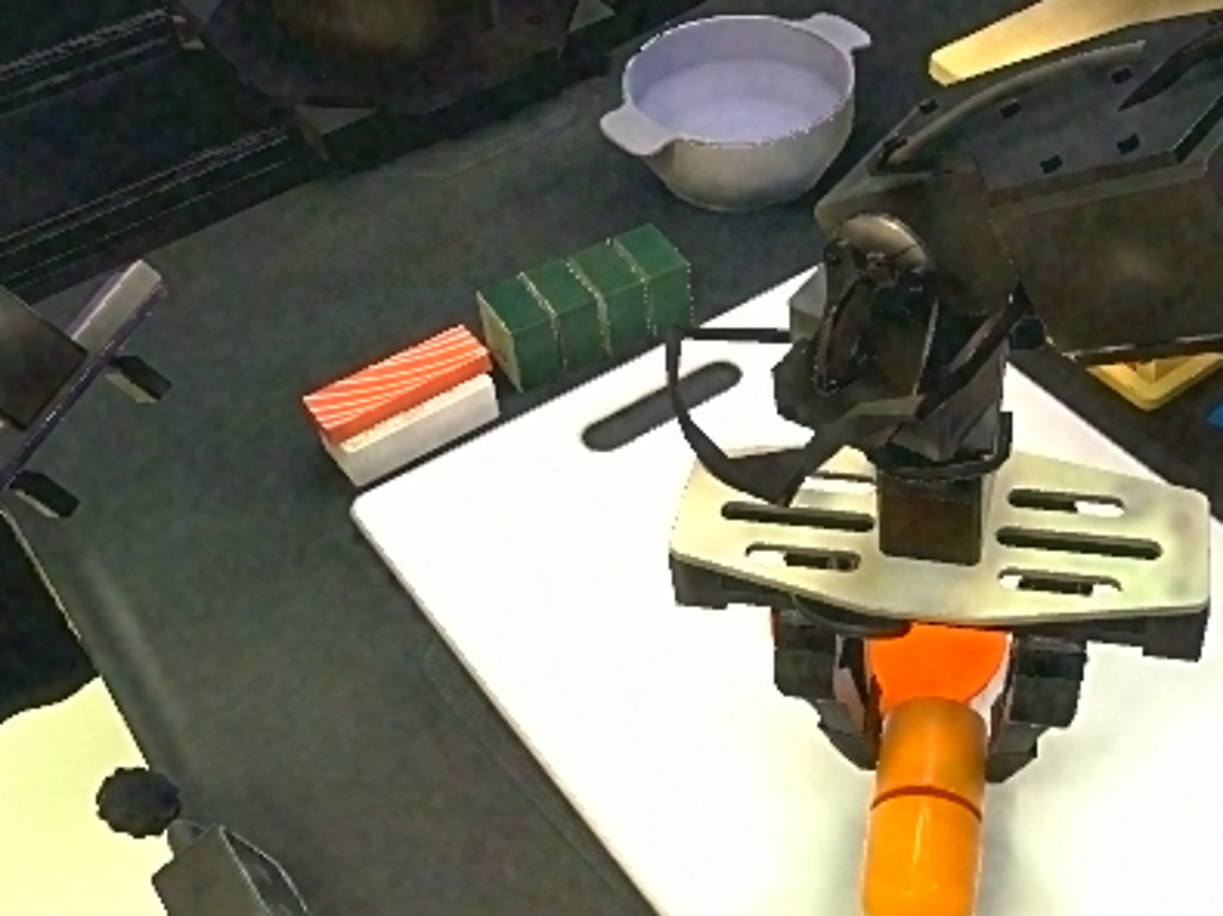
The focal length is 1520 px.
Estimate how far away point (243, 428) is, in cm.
67.8
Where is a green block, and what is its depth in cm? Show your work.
Location: (500, 311)
Opposite edges: (498, 282), (541, 383)
Size in pixels = √((541 - 498)² + (383 - 282)²) = 110 px
Physical size ≈ 4.9 cm
Distance from the camera = focal length × physical size / size in pixels = 1520 × 4.9 / 110 = 67.7 cm
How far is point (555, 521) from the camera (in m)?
0.624
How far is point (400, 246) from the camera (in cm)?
76.6
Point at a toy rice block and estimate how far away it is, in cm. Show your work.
Location: (441, 422)
Opposite edges: (337, 463), (494, 400)
Size in pixels = √((494 - 337)² + (463 - 400)²) = 169 px
Physical size ≈ 7.2 cm
Distance from the camera = focal length × physical size / size in pixels = 1520 × 7.2 / 169 = 64.8 cm
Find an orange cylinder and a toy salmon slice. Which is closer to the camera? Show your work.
Orange cylinder: at (905, 892), depth ≈ 46.0 cm
Toy salmon slice: at (416, 382), depth ≈ 64.8 cm
Compare the depths: 46.0 < 64.8
Answer: orange cylinder
